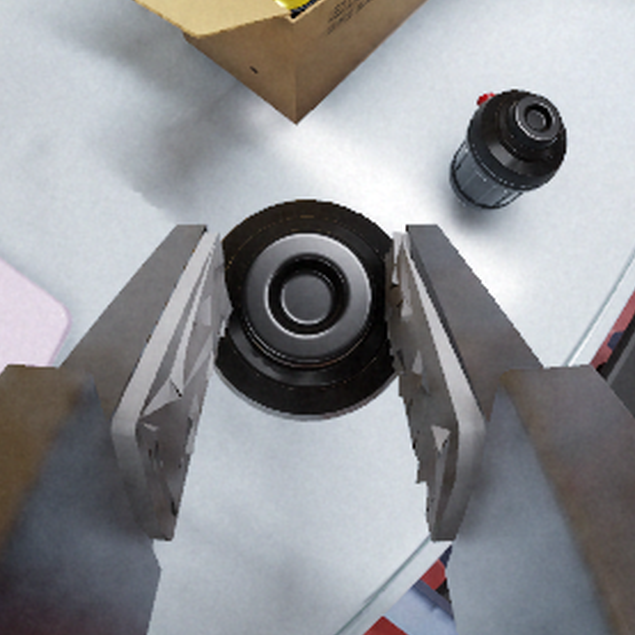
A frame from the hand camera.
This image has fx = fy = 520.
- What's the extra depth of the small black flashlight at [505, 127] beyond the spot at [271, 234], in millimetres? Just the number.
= 87
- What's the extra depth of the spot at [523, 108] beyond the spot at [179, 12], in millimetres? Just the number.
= 37
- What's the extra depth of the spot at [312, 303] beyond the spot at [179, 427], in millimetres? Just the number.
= 27
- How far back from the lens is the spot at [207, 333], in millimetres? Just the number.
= 61
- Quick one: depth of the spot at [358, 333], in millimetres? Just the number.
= 71
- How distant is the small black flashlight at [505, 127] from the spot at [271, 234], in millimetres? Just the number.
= 125
